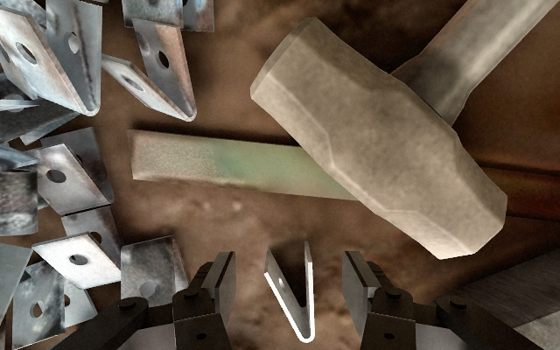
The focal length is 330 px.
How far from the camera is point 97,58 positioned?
5.10 inches

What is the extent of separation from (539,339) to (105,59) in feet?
0.722

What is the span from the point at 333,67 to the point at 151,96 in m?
0.081

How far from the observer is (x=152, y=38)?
0.146 metres

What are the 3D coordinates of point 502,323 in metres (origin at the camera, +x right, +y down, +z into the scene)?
(0.063, 0.042, 0.093)

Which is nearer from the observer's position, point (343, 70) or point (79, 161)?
point (343, 70)

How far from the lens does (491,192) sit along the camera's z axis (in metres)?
0.139

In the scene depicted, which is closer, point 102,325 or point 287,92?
point 102,325

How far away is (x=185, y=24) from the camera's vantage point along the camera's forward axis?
15.9cm

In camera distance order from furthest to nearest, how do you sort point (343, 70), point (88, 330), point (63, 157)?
point (63, 157), point (343, 70), point (88, 330)

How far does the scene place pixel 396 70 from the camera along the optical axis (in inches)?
5.47

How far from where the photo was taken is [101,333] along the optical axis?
8.9 cm

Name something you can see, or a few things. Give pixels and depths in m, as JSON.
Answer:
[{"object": "hammer", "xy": [401, 150], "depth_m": 0.126}, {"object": "open bracket", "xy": [76, 82], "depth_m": 0.137}, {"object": "grey metal bracket", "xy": [294, 311], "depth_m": 0.174}, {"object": "flat steel strip", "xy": [248, 174], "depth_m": 0.177}]

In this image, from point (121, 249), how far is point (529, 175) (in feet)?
0.729

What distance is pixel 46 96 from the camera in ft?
0.452

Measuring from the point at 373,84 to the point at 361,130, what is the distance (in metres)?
0.018

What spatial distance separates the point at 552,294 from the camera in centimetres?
15.8

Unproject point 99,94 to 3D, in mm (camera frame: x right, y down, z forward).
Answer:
(-74, -33, 136)
